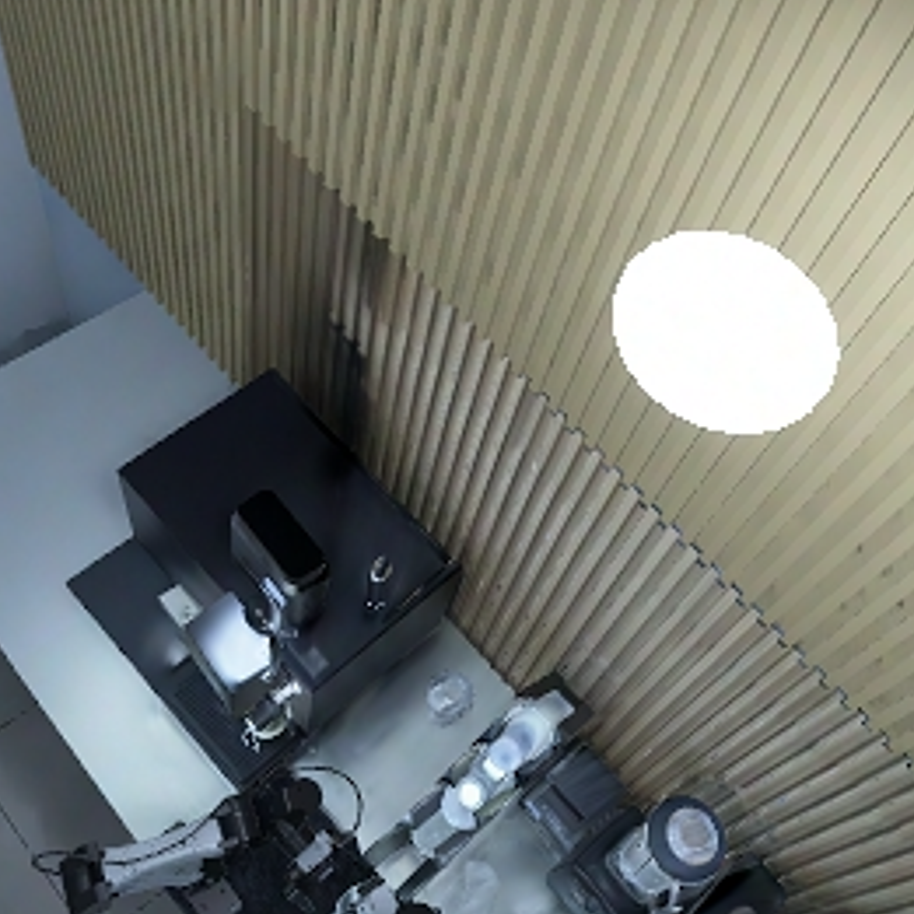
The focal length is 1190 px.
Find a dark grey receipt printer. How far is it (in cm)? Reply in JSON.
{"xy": [593, 800], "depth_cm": 230.4}
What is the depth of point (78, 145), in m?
2.610
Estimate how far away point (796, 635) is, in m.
1.593
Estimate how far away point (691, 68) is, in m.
1.164
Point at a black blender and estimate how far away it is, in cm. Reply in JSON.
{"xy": [590, 905], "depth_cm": 218.0}
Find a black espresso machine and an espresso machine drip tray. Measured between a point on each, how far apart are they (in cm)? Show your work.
Black espresso machine: at (348, 506), depth ≈ 226.5 cm
Espresso machine drip tray: at (131, 614), depth ≈ 239.1 cm
Offset in the image plane ≈ 50.9 cm
Depth offset = 239.1 - 226.5 = 12.6 cm
Straight-line distance = √(offset in the image plane² + depth offset²) = √(50.9² + 12.6²) = 52.4 cm
